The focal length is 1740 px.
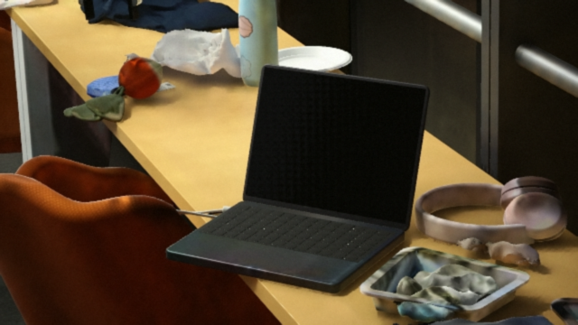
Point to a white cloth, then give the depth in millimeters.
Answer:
(208, 47), 3194 millimeters

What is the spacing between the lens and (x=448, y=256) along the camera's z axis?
230.0 centimetres

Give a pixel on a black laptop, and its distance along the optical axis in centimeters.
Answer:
(347,203), 248.6 centimeters

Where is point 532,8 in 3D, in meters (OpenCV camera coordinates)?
(0.376, -0.238, 2.693)

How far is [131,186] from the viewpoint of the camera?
3.15 m

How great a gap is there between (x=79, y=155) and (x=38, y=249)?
1210mm

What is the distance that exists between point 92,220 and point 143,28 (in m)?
1.11

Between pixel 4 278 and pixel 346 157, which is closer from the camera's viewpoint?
pixel 346 157

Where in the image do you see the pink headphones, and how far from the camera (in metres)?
(541, 203), 2.408 metres

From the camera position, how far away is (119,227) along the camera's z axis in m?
2.47

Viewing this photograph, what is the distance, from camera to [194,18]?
3493mm

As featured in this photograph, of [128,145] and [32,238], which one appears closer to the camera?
[32,238]

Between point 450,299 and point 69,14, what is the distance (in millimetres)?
1672

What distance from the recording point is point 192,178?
106.34 inches

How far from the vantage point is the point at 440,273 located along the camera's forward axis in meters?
2.25

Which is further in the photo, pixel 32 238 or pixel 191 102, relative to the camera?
pixel 191 102

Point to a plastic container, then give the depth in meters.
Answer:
(405,286), 2.208 meters

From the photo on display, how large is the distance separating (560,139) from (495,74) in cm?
16.5

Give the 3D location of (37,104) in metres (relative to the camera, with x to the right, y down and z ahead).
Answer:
(-0.538, -0.125, 3.730)

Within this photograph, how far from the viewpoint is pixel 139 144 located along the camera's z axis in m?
2.85

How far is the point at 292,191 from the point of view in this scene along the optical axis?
8.296 feet
